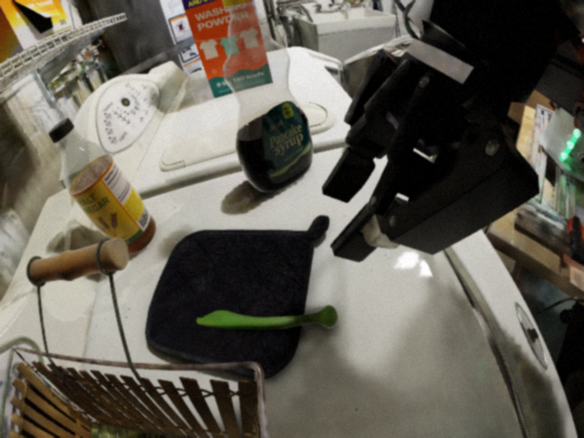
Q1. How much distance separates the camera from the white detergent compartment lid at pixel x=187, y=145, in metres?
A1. 0.454 meters

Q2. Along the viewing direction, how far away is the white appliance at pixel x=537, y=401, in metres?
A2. 0.145 meters

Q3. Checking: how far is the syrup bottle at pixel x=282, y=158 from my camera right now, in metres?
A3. 0.323 meters

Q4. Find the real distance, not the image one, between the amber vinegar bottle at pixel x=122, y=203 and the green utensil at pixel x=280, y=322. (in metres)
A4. 0.222 meters

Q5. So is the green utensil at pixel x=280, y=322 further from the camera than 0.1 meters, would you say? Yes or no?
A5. yes

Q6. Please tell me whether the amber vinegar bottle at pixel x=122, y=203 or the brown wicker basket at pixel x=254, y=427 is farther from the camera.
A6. the amber vinegar bottle

